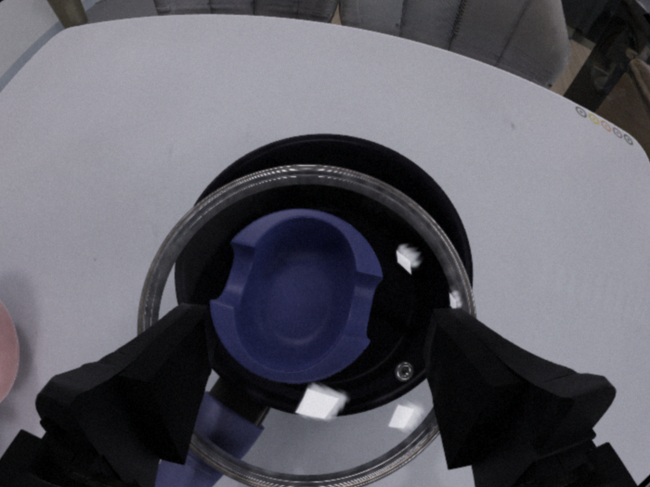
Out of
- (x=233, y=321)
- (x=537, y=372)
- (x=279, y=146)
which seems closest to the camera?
(x=537, y=372)

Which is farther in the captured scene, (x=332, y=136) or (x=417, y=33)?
(x=417, y=33)

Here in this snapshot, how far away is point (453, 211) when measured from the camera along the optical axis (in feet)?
0.596

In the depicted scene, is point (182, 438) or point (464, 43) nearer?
point (182, 438)

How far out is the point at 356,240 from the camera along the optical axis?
11.0cm

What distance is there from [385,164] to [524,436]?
17.5 centimetres

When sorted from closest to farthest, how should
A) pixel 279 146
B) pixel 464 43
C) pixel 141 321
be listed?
pixel 141 321 → pixel 279 146 → pixel 464 43

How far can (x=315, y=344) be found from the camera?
0.358 feet

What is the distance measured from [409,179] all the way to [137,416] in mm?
189

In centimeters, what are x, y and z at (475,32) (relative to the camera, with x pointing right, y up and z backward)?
(33.0, 45.8, -55.2)

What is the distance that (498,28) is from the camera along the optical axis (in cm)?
51.0

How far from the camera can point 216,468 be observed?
11.4 centimetres

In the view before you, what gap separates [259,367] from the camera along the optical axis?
9.3 centimetres

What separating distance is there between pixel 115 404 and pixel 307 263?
0.082 metres

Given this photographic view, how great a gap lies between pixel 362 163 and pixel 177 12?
0.779 m

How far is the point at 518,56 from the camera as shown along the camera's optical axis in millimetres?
504

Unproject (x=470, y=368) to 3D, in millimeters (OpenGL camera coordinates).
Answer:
(40, -35, -79)

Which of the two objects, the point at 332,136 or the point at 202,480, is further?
the point at 332,136

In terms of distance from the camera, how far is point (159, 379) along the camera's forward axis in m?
0.071

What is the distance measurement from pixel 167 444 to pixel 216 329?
0.133 ft

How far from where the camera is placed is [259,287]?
11.7cm

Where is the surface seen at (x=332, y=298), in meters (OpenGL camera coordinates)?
(0.003, -0.020, -0.117)

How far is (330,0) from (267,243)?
24.52 inches
